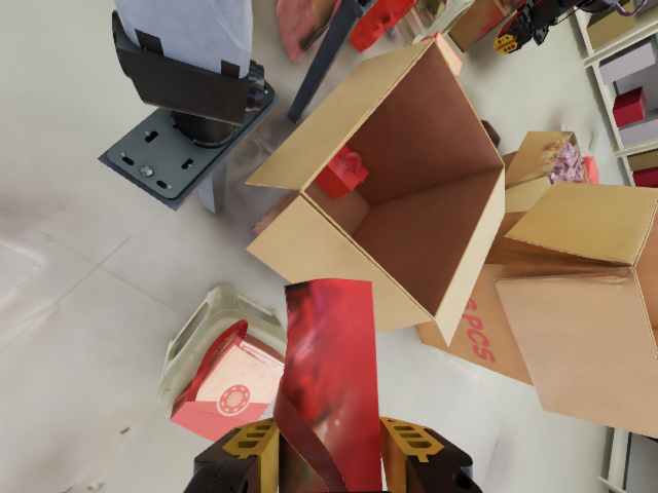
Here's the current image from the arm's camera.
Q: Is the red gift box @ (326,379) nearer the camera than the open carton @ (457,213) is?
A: Yes
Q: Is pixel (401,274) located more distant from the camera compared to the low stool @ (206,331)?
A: Yes
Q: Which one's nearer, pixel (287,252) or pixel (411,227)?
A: Pixel (287,252)
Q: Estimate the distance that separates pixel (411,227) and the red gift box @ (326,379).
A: 23.1 inches
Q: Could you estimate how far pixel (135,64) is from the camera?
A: 4.8 inches
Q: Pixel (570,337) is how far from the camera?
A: 20.5 inches
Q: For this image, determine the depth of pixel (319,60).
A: 22.8 inches
